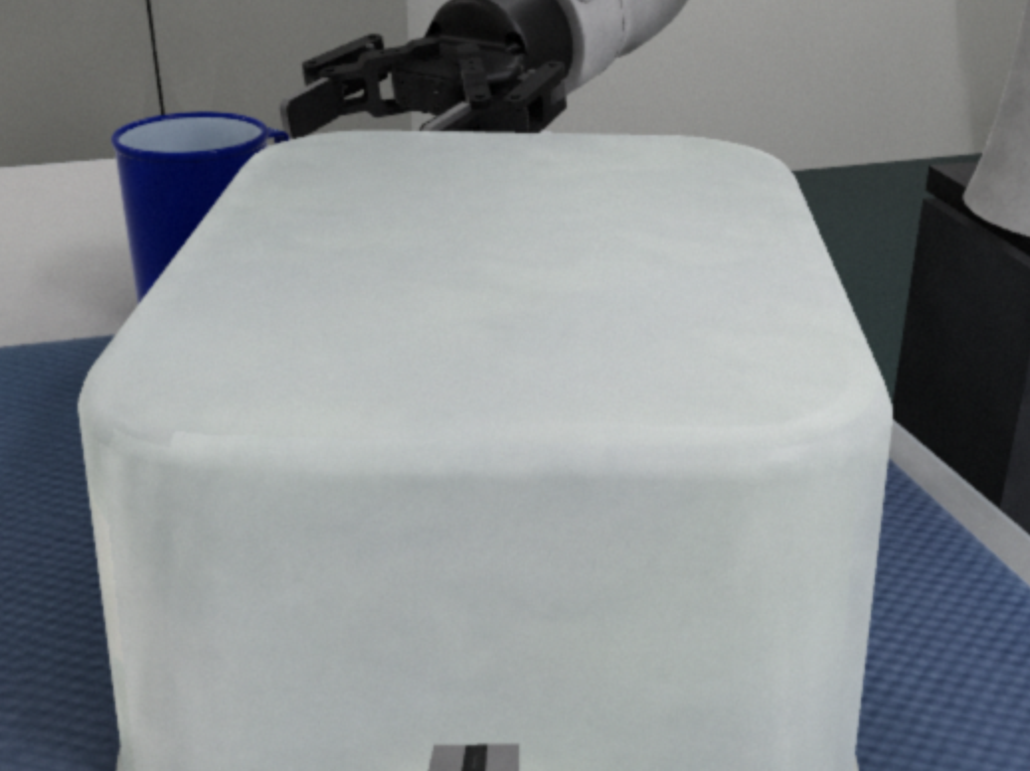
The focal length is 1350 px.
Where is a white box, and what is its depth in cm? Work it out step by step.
Pixel: (665, 434)
Edges: (87, 486), (882, 510)
Span in pixels = sqrt((882 - 87)^2 + (510 - 486)^2) = 795 px
Physical span ≈ 17.5 cm
Depth = focal length * physical span / span in pixels = 1350 * 17.5 / 795 = 29.7 cm
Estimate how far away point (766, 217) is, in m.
0.402
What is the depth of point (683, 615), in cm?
29.6
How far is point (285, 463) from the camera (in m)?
0.282
